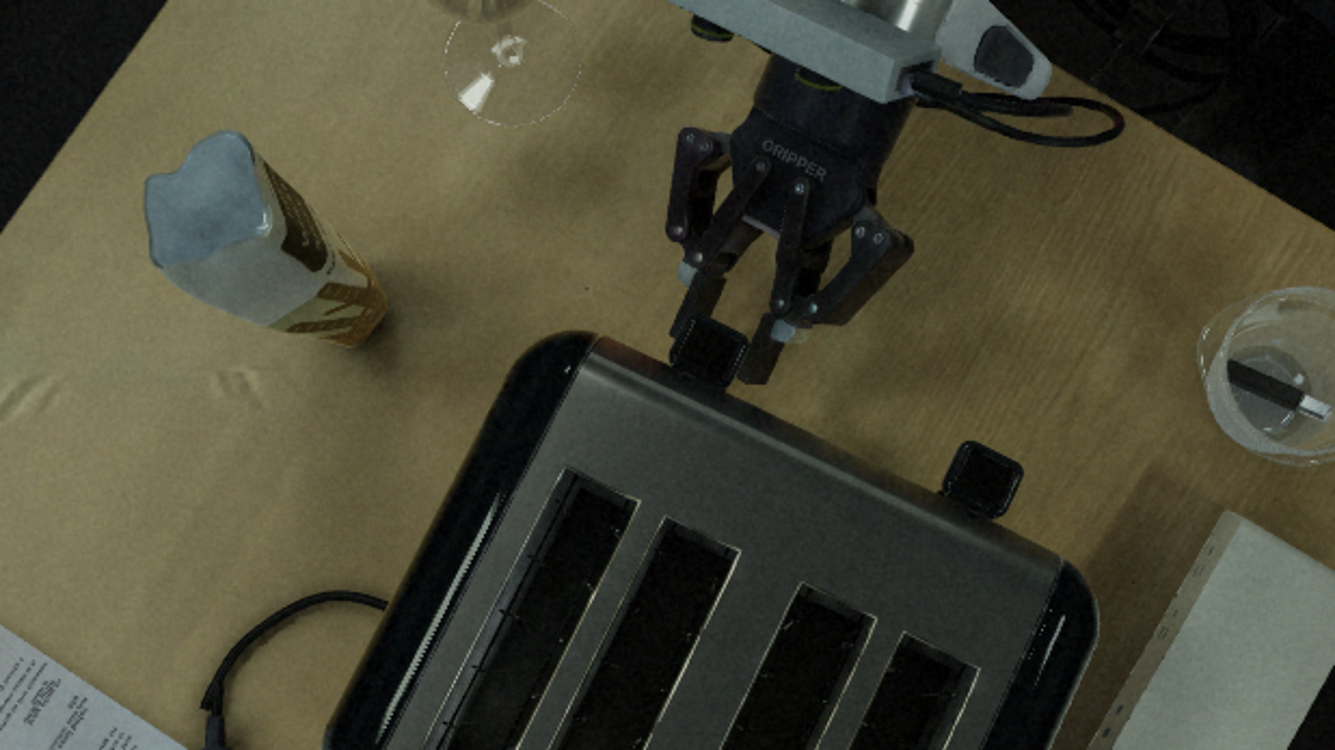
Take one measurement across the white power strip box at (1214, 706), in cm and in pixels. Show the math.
True size: about 8.7 cm
Endpoints: (1136, 661), (1287, 748)
Size in pixels = sqrt((1287 - 1136)^2 + (748 - 661)^2) = 174 px
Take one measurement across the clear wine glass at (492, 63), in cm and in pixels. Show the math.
True size: about 8.0 cm
Endpoints: (442, 63), (583, 63)
Size in pixels = 583 - 442 = 141 px
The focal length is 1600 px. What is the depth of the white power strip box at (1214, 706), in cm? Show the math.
Depth = focal length * true size / size in pixels = 1600 * 8.7 / 174 = 80.0 cm
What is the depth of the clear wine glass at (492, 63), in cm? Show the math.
Depth = focal length * true size / size in pixels = 1600 * 8.0 / 141 = 90.8 cm
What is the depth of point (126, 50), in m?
1.692
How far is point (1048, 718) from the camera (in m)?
0.685
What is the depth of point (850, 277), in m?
0.769
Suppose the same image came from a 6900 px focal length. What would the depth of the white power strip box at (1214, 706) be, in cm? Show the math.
Depth = focal length * true size / size in pixels = 6900 * 8.7 / 174 = 345.0 cm
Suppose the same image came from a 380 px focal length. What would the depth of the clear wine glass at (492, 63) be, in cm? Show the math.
Depth = focal length * true size / size in pixels = 380 * 8.0 / 141 = 21.6 cm
